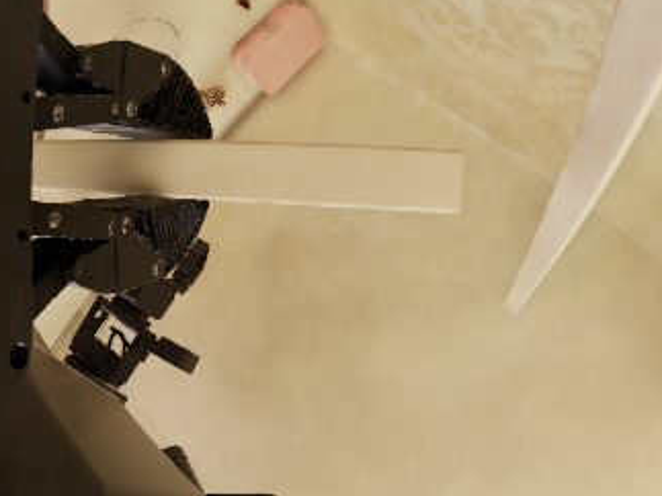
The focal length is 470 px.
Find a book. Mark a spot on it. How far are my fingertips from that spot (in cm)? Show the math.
Where the fingertips would meet: pixel (183, 167), depth ≈ 19.3 cm
Book: pixel (271, 183), depth ≈ 14.9 cm
Forward = object depth − fingertip depth = 14.9 − 19.3 = -4.4 cm
Right of the fingertips ≈ 4.5 cm
Down from the fingertips ≈ 0.9 cm
Distance = √(forward² + right² + down²) = √((-4.4)² + 4.5² + 0.9²) = 6.4 cm
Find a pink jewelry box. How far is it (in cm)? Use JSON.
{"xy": [267, 52], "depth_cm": 76.4}
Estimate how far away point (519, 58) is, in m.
0.493
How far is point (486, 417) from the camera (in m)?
0.583
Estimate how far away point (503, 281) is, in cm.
64.0
